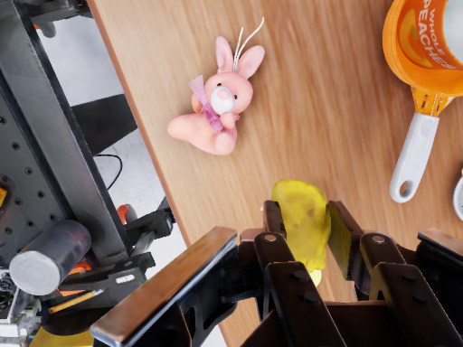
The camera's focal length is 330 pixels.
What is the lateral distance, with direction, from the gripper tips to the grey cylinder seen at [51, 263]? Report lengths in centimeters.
18.9 cm left
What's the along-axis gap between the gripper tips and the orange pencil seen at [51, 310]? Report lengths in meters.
0.139 m
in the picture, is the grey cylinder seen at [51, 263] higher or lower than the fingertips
lower
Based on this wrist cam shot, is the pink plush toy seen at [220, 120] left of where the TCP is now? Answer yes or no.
yes
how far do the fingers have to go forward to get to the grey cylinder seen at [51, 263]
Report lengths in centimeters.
7.5 cm
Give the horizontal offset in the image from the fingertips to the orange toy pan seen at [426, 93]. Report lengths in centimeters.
9.6 cm right
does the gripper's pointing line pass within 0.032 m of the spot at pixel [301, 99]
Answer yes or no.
no
